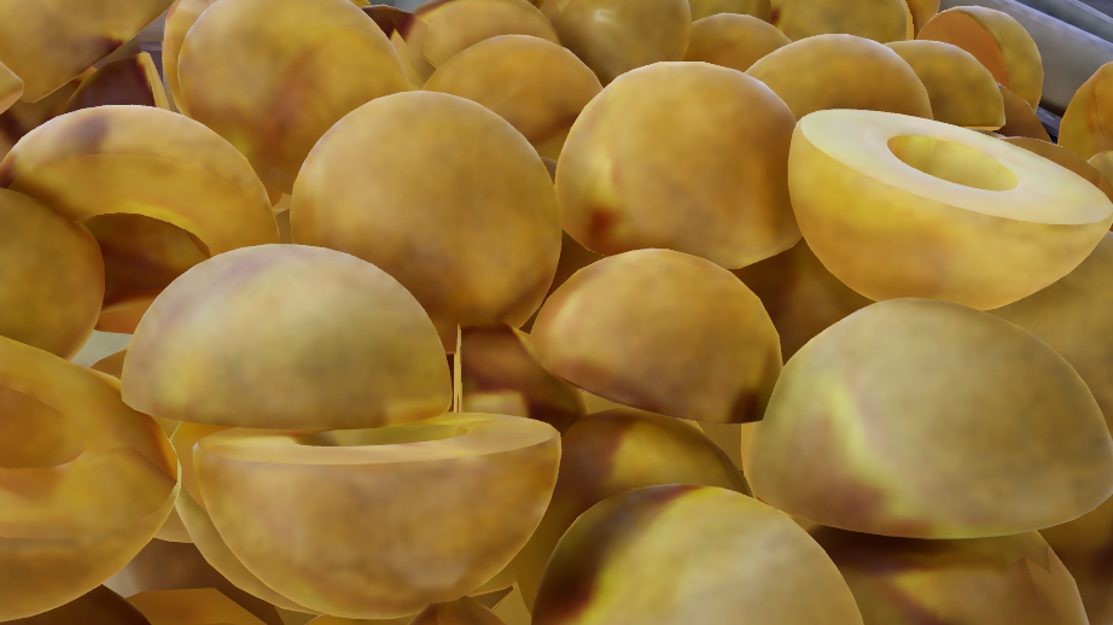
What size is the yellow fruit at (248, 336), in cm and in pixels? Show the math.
Real span ≈ 5.5 cm
Endpoints: (133, 336), (439, 336)
Apparent span = 439 - 133 = 306 px
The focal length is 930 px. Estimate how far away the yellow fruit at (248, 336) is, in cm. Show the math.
Distance from the camera = focal length · real span / apparent span = 930 · 5.5 / 306 = 16.7 cm
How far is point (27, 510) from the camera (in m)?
0.136
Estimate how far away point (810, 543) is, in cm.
16.1
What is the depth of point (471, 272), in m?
0.204
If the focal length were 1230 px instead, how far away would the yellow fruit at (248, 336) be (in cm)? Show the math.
Distance from the camera = focal length · real span / apparent span = 1230 · 5.5 / 306 = 22.1 cm
